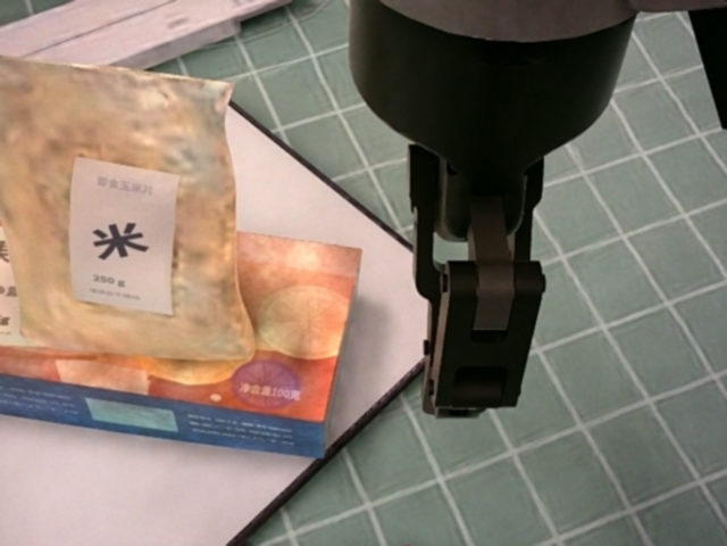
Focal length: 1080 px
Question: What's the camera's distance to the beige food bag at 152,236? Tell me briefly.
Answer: Roughly 0.461 m from the viewpoint.

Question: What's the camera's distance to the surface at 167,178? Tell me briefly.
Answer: Roughly 0.451 m from the viewpoint.

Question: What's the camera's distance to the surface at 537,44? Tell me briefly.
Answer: Roughly 0.252 m from the viewpoint.

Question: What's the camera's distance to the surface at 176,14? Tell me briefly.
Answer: Roughly 0.671 m from the viewpoint.

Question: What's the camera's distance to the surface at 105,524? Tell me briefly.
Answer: Roughly 0.511 m from the viewpoint.

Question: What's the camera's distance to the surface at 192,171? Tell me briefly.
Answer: Roughly 0.451 m from the viewpoint.

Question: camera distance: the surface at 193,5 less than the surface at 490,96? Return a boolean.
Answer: false

